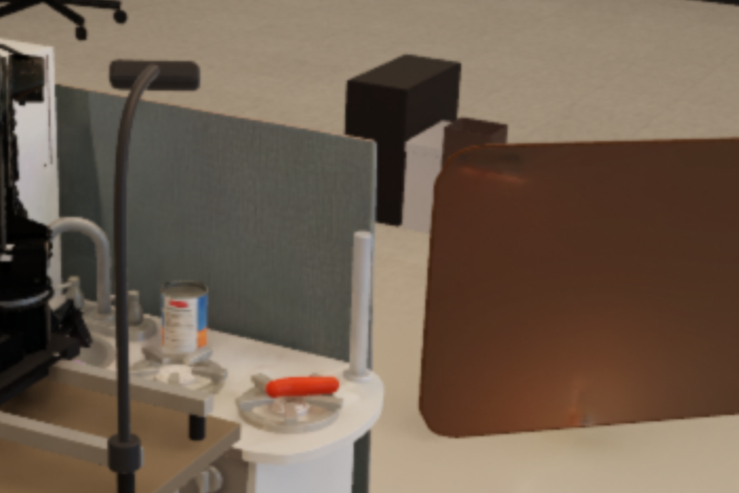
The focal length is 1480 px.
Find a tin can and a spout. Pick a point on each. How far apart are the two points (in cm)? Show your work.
Tin can: at (184, 338), depth ≈ 204.8 cm
Spout: at (100, 237), depth ≈ 206.1 cm
Gap in the image plane ≈ 18.4 cm
Depth gap = 206.1 - 204.8 = 1.3 cm
Distance = √(gap in the image plane² + depth gap²) = √(18.4² + 1.3²) = 18.4 cm
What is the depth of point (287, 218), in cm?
206.8
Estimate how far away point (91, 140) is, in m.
2.156
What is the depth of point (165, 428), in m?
1.611
